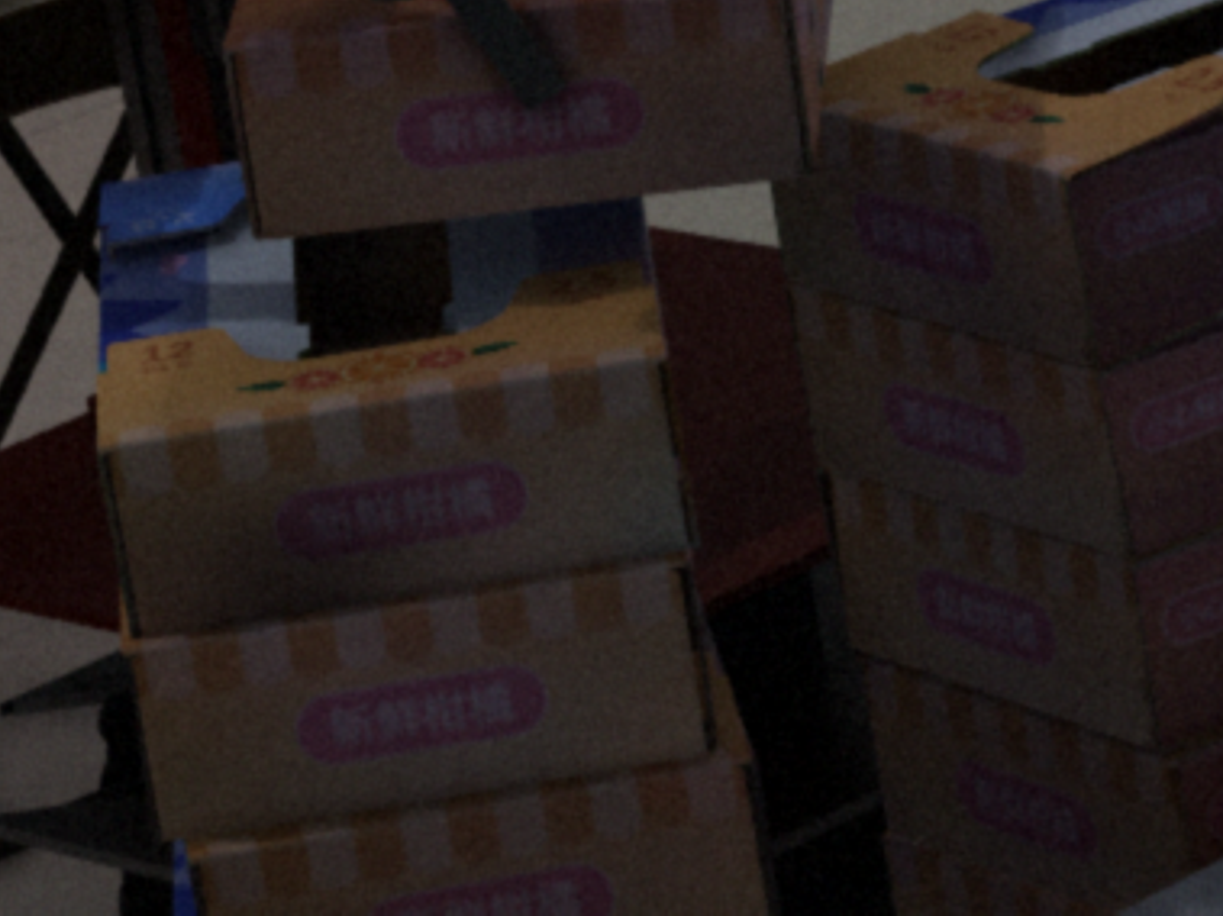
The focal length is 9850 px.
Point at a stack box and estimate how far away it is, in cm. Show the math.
Pixel: (346, 736)
Edge pixels: (135, 716), (702, 640)
Size in pixels = √((702 − 135)² + (716 − 640)²) = 572 px
Actual size ≈ 25.0 cm
Depth = focal length × actual size ÷ size in pixels = 9850 × 25.0 ÷ 572 = 430.5 cm
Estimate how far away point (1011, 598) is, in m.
4.581
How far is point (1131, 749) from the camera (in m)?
4.531
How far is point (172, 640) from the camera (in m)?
4.298
